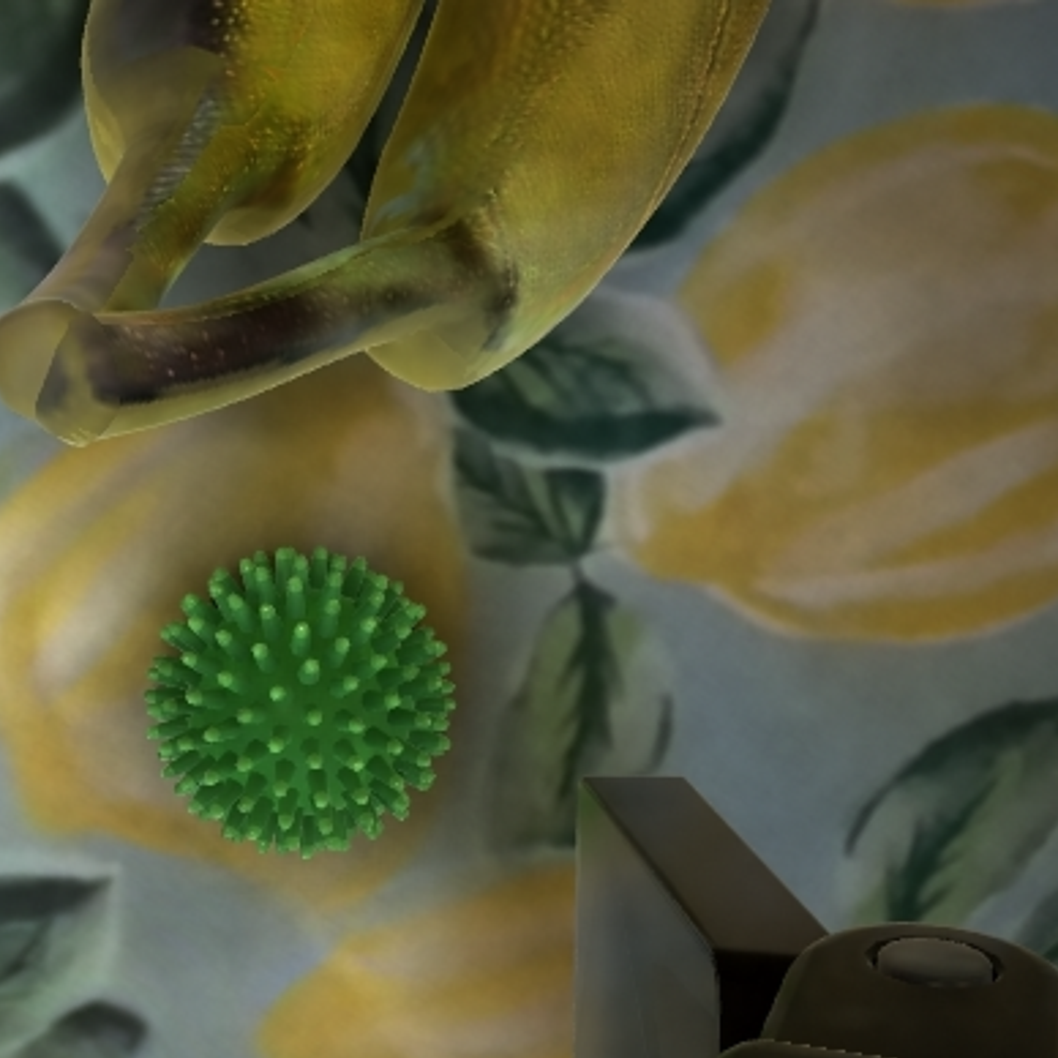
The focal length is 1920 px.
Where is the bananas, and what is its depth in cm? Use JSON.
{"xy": [282, 104], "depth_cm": 19.8}
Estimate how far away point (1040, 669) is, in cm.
25.4
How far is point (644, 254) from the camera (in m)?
0.25
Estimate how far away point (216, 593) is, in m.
0.23
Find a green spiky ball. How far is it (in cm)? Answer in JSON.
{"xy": [342, 666], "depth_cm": 22.5}
